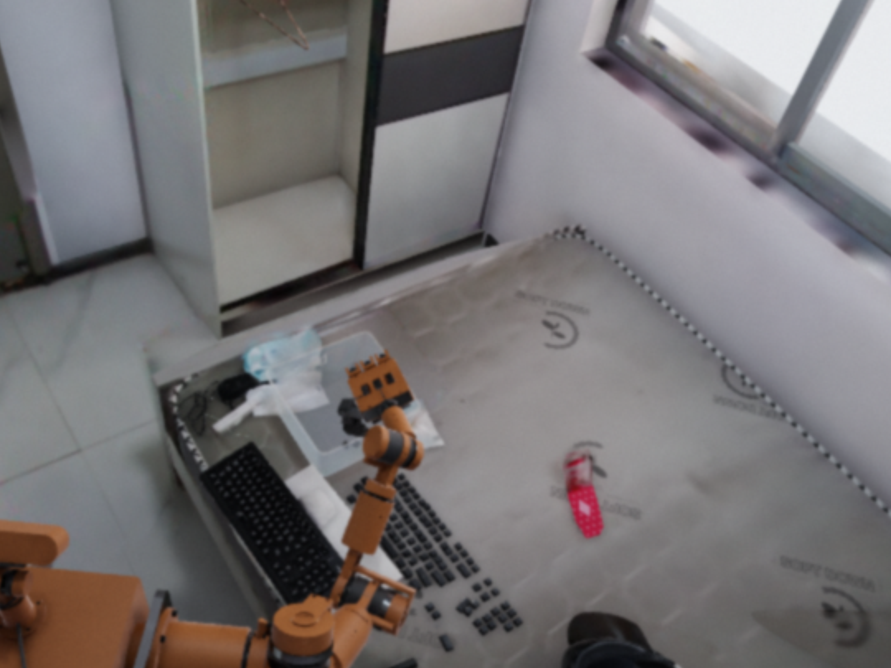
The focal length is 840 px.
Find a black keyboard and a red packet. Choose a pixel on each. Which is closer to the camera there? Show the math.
Black keyboard: pixel (306, 556), depth ≈ 179.5 cm
Red packet: pixel (576, 461), depth ≈ 219.8 cm
Comparison: 179.5 < 219.8
Answer: black keyboard
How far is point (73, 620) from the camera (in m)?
1.22
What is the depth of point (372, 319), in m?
2.45
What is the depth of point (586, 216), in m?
2.87
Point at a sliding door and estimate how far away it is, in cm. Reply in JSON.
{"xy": [446, 17], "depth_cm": 252.8}
